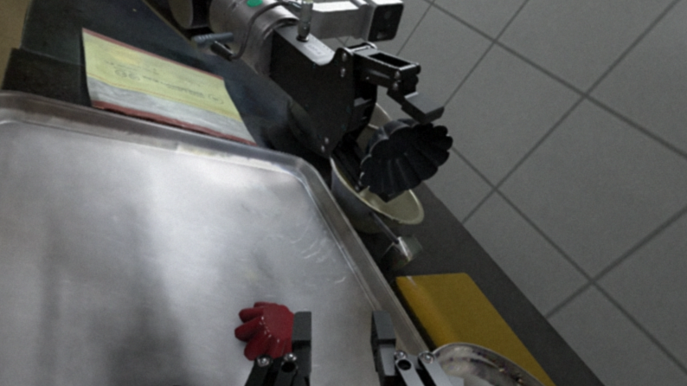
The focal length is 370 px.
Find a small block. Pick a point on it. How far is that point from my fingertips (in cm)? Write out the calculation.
Where the fingertips would meet: pixel (341, 331), depth ≈ 17.0 cm
Small block: pixel (399, 258), depth ≈ 50.6 cm
Forward = object depth − fingertip depth = 50.6 − 17.0 = 33.6 cm
Right of the fingertips ≈ 8.8 cm
Down from the fingertips ≈ 4.2 cm
Total distance = √(forward² + right² + down²) = √(33.6² + 8.8² + 4.2²) = 35.0 cm
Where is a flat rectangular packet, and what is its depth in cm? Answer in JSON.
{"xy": [111, 89], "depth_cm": 49.8}
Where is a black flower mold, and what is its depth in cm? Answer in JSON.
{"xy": [428, 145], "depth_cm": 25.6}
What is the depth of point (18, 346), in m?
0.232
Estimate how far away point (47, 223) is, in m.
0.304
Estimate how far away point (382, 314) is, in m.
0.169
